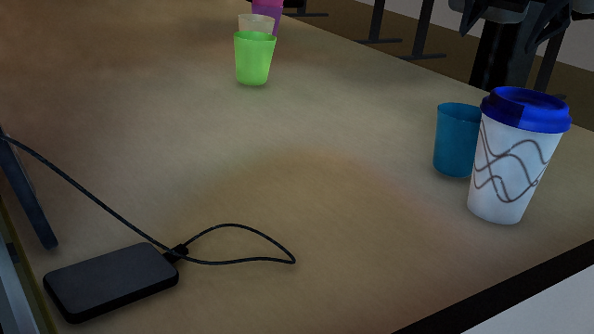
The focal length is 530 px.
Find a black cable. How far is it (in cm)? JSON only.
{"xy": [183, 251], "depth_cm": 48.0}
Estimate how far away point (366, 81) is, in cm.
109.1
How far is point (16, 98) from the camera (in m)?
0.79
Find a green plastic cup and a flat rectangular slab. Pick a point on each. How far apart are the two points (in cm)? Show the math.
Green plastic cup: at (255, 61), depth ≈ 94.3 cm
Flat rectangular slab: at (85, 279), depth ≈ 43.2 cm
Gap in the image plane ≈ 29.4 cm
Depth gap = 94.3 − 43.2 = 51.1 cm
Straight-line distance = √(gap in the image plane² + depth gap²) = √(29.4² + 51.1²) = 59.0 cm
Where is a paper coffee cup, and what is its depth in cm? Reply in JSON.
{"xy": [503, 157], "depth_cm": 58.0}
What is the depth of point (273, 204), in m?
0.60
